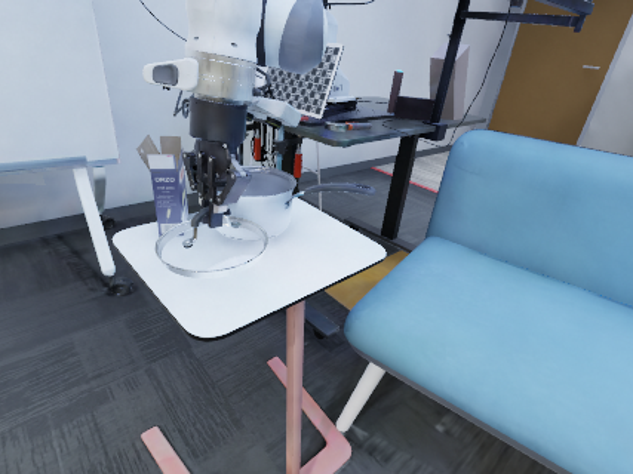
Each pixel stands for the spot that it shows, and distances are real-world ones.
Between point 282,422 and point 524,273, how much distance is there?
0.806 metres

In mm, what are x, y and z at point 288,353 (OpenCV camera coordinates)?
(-53, 216, 660)

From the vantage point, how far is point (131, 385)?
108.3 centimetres

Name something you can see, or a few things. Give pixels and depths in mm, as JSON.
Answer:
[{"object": "clear glass pot lid", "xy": [217, 255], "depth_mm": 497}, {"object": "orzo pasta box", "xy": [172, 200], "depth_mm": 638}]

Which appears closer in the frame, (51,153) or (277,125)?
(277,125)

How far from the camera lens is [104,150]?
1.459 m

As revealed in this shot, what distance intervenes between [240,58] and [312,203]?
2027 mm

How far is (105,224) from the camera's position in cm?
187.8

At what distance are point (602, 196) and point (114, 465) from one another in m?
1.381

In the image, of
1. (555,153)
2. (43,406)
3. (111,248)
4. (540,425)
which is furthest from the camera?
(111,248)

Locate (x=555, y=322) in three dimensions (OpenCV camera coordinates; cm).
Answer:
(54.1, 19.3, 80.5)

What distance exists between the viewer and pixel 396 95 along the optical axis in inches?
49.71

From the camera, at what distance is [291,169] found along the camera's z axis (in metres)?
1.161

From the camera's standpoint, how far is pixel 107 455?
90.2 cm

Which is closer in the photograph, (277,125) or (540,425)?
(277,125)

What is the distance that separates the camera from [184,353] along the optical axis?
121.1cm

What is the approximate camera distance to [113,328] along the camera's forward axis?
1.282 m

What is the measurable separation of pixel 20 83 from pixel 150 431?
4.014ft
